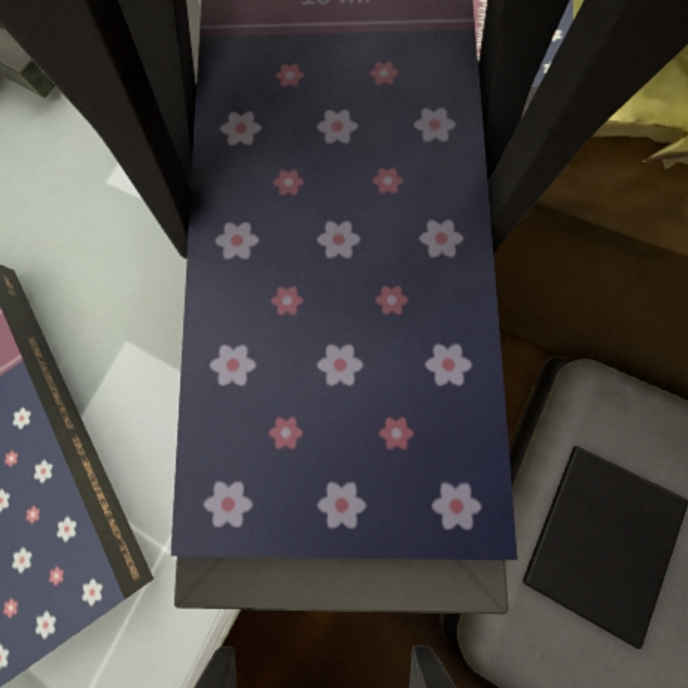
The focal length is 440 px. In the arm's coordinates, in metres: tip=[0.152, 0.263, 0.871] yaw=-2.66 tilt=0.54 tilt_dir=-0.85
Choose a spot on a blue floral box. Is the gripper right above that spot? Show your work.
Blue floral box: pixel (2, 502)
Where the gripper would land: (375, 445)
Error right in the picture ≈ -0.137 m
Error up in the picture ≈ 0.015 m, ignoring height (the point only appears below the landing spot because of the viewpoint)
Picture right, in the arm's axes = (cos(yaw), sin(yaw)) = (cos(-2.66), sin(-2.66)) = (-0.886, -0.463)
Picture up, in the arm's axes = (-sin(yaw), cos(yaw)) = (0.463, -0.886)
Move = error right × picture right + error up × picture up = -0.137 × (-0.886, -0.463) + 0.015 × (0.463, -0.886) = (0.128, 0.050) m
Target = tip + move = (0.152, 0.263) + (0.128, 0.050) = (0.280, 0.313) m
Length of the move = √(0.128² + 0.050²) = 0.137 m
Lined up (within 0.02 m)? 0.137 ≥ 0.02, so no
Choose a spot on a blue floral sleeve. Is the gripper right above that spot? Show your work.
Blue floral sleeve: pixel (341, 258)
Where the gripper would land: (375, 445)
Error right in the picture ≈ 0.007 m, ignoring height (the point only appears left of the landing spot because of the viewpoint)
Error up in the picture ≈ 0.075 m
Picture right, in the arm's axes = (cos(yaw), sin(yaw)) = (cos(-2.66), sin(-2.66)) = (-0.886, -0.463)
Picture up, in the arm's axes = (-sin(yaw), cos(yaw)) = (0.463, -0.886)
Move = error right × picture right + error up × picture up = 0.007 × (-0.886, -0.463) + 0.075 × (0.463, -0.886) = (0.029, -0.070) m
Target = tip + move = (0.152, 0.263) + (0.029, -0.070) = (0.181, 0.193) m
Length of the move = √(0.029² + (-0.070)²) = 0.076 m
Lined up (within 0.02 m)? 0.076 ≥ 0.02, so no
